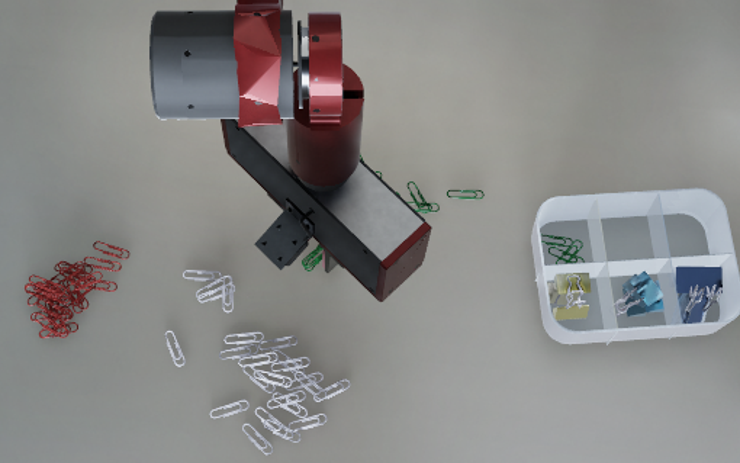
<question>Let me know the depth of the spot at [243, 341].
(A) 870.7 cm (B) 415.6 cm (C) 94.6 cm (D) 198.3 cm</question>
<answer>C</answer>
<question>Compute the depth difference, the yellow binder clips at [570, 314] minus the spot at [337, 160].
(A) 19.4 cm (B) 10.0 cm</question>
<answer>A</answer>
<question>Which is closer to the camera if you compare the spot at [325, 238] and the spot at [285, 13]?
(A) the spot at [285, 13] (B) the spot at [325, 238]</question>
<answer>A</answer>
<question>Quick one: depth of the spot at [369, 266]?
(A) 39.2 cm (B) 82.4 cm</question>
<answer>B</answer>
<question>What's the distance from my viewpoint to the teal binder clips at [649, 288]?
(A) 181.4 cm (B) 94.9 cm</question>
<answer>B</answer>
<question>Which is nearer to us in this shot, the spot at [298, 126] or the spot at [724, 211]?
(A) the spot at [298, 126] (B) the spot at [724, 211]</question>
<answer>A</answer>
<question>Estimate the distance that separates the teal binder clips at [649, 288] and the yellow binder clips at [570, 314].
(A) 3.9 cm (B) 6.2 cm (C) 2.5 cm (D) 1.6 cm</question>
<answer>B</answer>
<question>Give the 3D distance separating the spot at [724, 211] and the spot at [369, 266].
(A) 62.8 cm (B) 30.9 cm (C) 259.8 cm (D) 127.7 cm</question>
<answer>B</answer>
